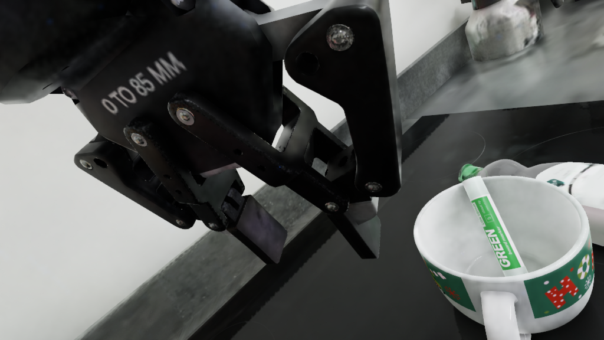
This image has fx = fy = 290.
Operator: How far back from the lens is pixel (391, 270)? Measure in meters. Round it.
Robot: 0.36 m.
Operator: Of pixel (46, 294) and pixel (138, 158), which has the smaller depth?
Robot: pixel (138, 158)
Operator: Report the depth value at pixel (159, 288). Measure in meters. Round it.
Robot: Roughly 0.46 m.
